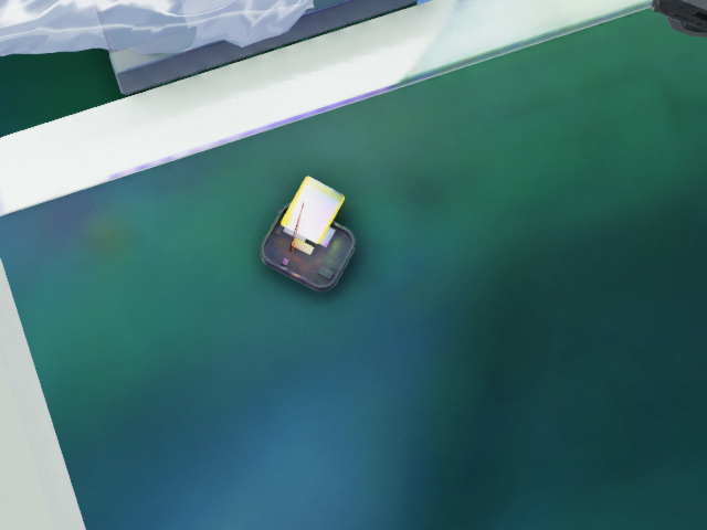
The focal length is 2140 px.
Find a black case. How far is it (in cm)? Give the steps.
Location: (299, 224)
Edges: (291, 278), (337, 192)
Span in the image = √((337 - 291)² + (278 - 192)²) = 98 px
Actual span ≈ 5.9 cm
Distance = focal length × actual span / span in the image = 2140 × 5.9 / 98 = 128.8 cm
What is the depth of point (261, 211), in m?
1.303
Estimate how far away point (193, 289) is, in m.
1.293
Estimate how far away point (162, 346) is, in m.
1.285
